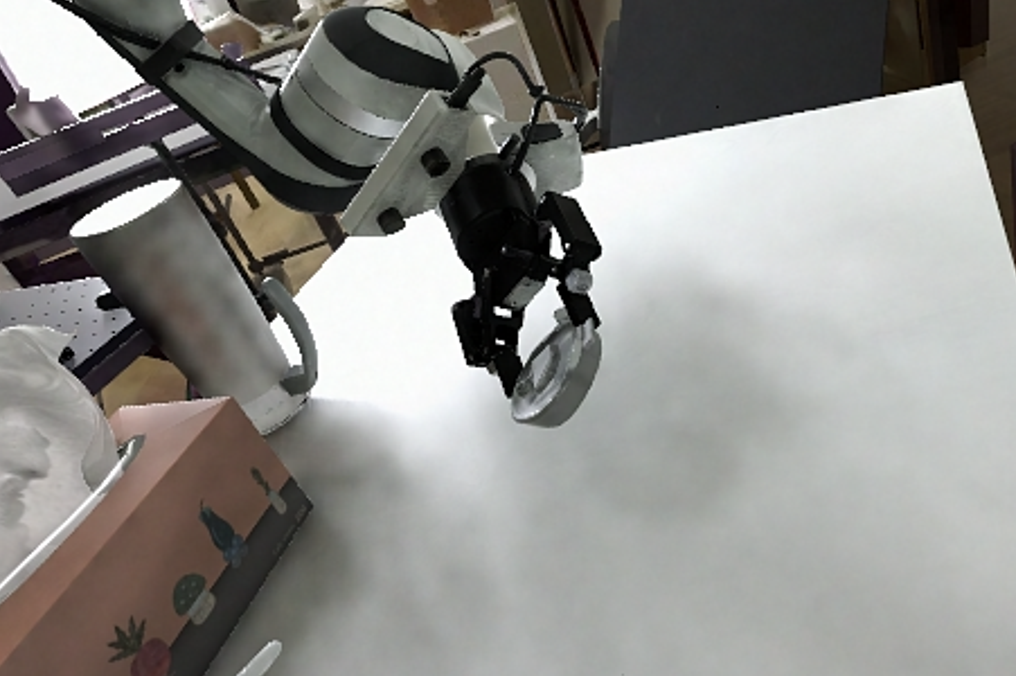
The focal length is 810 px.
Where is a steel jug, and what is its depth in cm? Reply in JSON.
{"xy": [170, 248], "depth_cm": 66.7}
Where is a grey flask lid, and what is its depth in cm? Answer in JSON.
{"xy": [575, 359], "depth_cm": 52.5}
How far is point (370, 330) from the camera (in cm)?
87.8
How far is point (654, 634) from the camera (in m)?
0.470
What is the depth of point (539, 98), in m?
0.601
